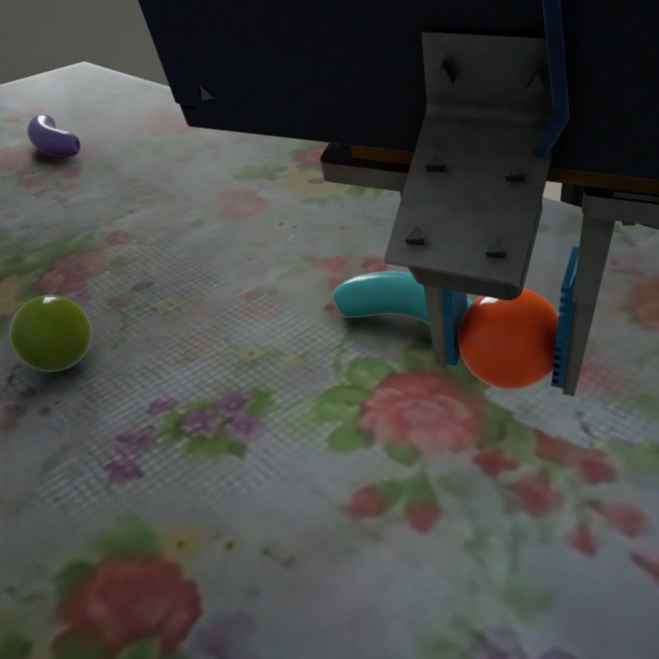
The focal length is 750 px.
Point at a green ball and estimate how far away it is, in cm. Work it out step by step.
Location: (40, 320)
Edge pixels: (22, 305), (78, 361)
Apparent size = √((78 - 22)² + (361 - 305)²) = 79 px
Actual size ≈ 3.2 cm
Distance = focal length × actual size / apparent size = 750 × 3.2 / 79 = 30.4 cm
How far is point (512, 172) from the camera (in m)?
0.14
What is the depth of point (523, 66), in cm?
14.1
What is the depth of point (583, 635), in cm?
20.8
